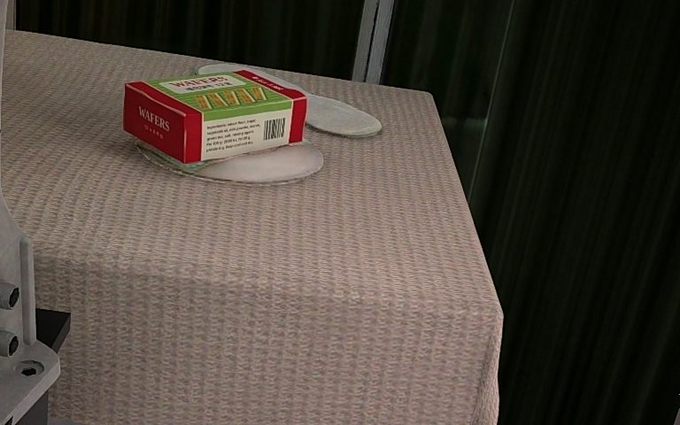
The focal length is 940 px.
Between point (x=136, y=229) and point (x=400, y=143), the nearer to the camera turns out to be point (x=136, y=229).
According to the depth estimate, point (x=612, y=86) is 134 centimeters from the camera.
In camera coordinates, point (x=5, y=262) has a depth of 51 centimeters.
